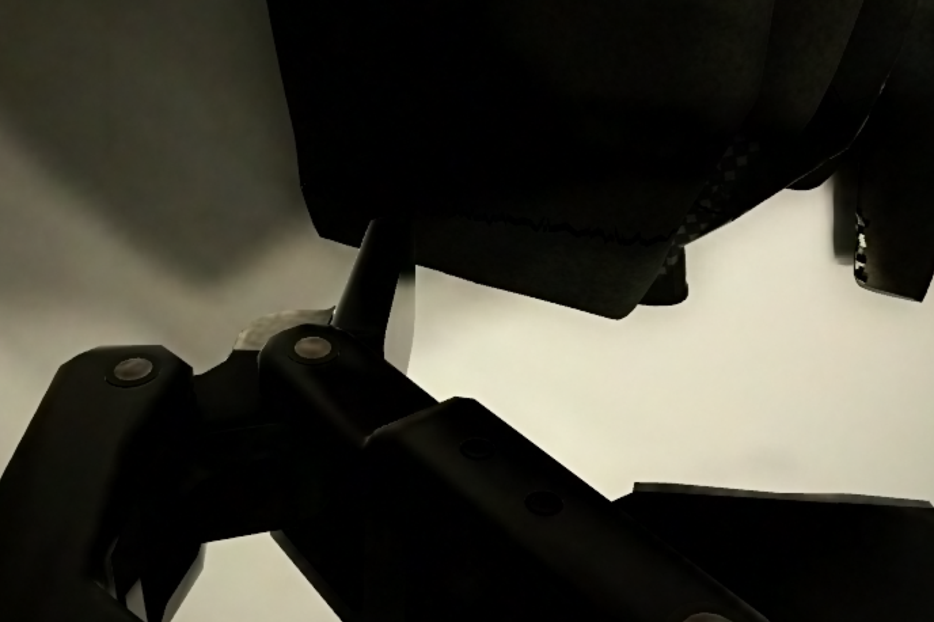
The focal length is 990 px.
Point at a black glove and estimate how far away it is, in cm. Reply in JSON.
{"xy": [368, 69], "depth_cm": 21.5}
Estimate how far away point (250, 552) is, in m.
0.324
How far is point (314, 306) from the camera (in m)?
0.283
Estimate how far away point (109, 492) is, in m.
0.089
